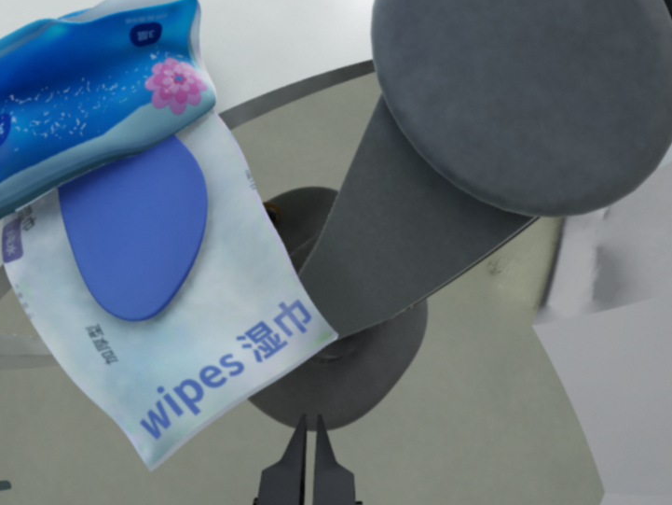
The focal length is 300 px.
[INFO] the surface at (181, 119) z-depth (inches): 4.9
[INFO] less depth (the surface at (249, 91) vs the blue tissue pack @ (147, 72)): blue tissue pack @ (147, 72)
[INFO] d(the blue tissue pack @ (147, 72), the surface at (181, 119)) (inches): 1.2
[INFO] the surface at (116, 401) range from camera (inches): 3.5
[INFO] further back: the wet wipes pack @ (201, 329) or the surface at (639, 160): wet wipes pack @ (201, 329)
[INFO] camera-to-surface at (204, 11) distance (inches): 7.3
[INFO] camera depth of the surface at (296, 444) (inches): 3.5
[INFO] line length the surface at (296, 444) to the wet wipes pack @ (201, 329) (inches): 2.5
